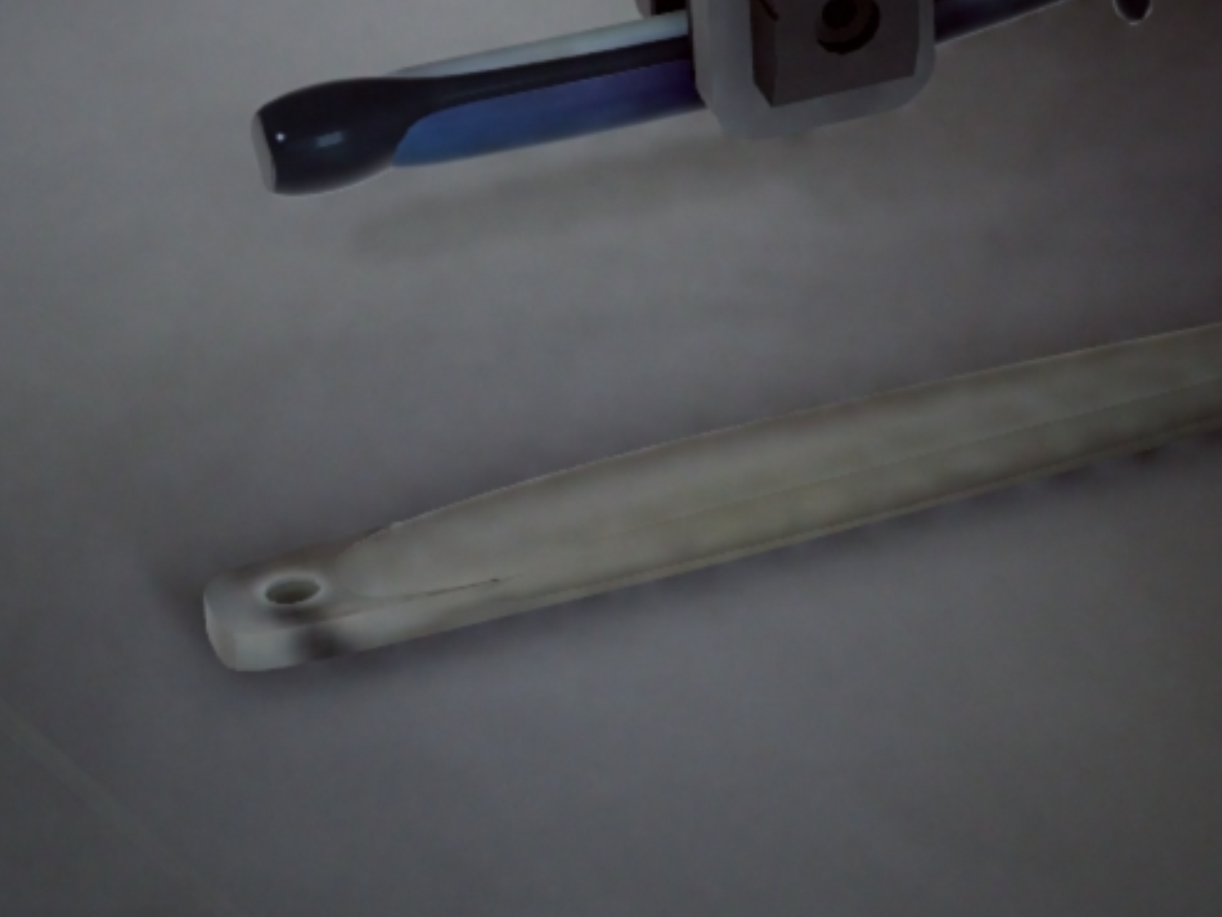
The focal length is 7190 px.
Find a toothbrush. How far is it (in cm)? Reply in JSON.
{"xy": [969, 426], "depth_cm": 63.7}
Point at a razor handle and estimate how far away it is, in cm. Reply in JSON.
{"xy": [550, 75], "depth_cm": 66.8}
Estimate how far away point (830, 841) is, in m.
0.602
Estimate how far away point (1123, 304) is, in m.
0.668
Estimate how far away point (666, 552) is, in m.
0.630
